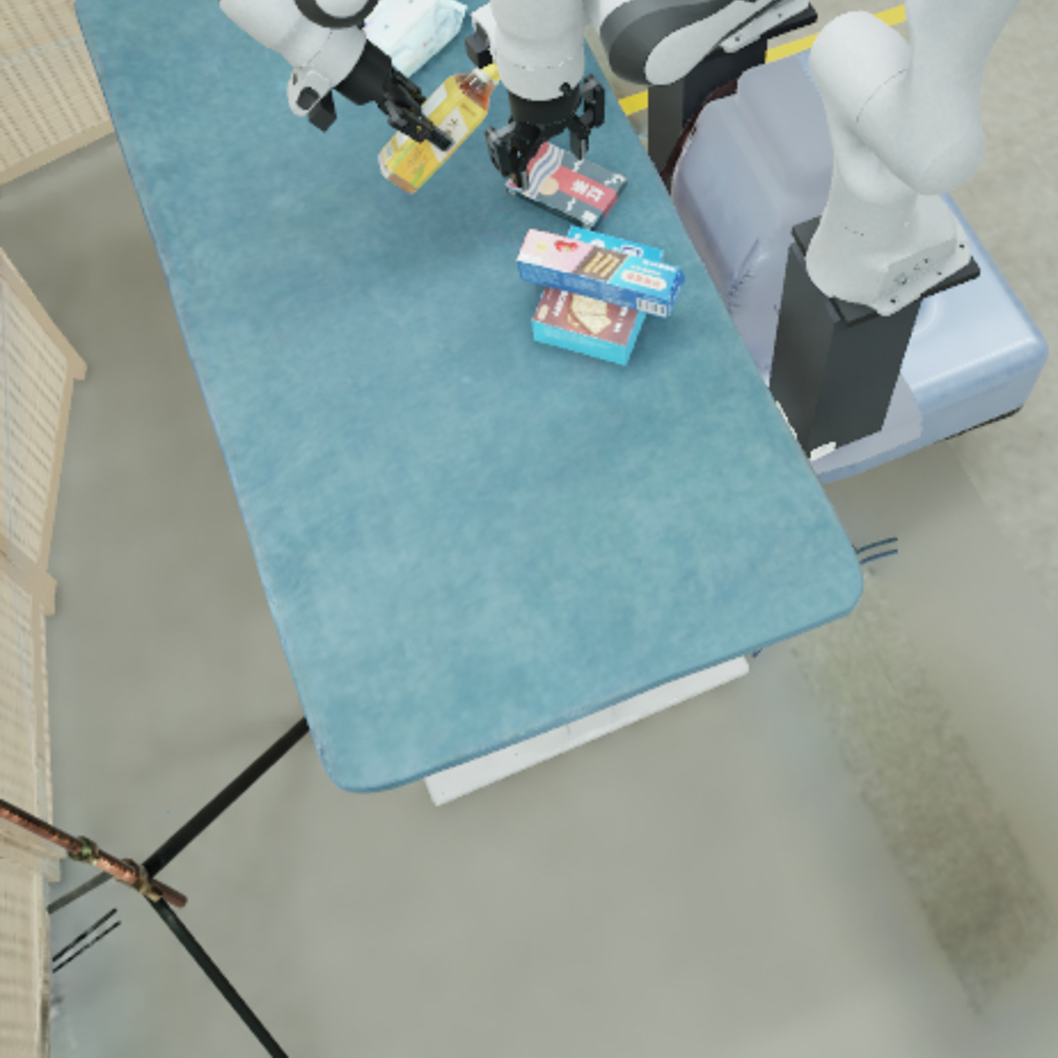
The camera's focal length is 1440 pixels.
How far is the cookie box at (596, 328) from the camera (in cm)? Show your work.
Actual span ≈ 13.8 cm
Edges: (536, 311), (636, 339)
Span in the image = √((636 - 536)² + (339 - 311)²) = 104 px
Distance = focal length × actual span / span in the image = 1440 × 13.8 / 104 = 191.1 cm
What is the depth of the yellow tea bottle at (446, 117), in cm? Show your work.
Actual span ≈ 18.5 cm
Edges: (390, 180), (486, 75)
Span in the image = √((486 - 390)² + (180 - 75)²) = 142 px
Distance = focal length × actual span / span in the image = 1440 × 18.5 / 142 = 187.6 cm
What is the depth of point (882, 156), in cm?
166.3
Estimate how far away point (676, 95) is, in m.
2.272
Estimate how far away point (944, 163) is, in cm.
161.4
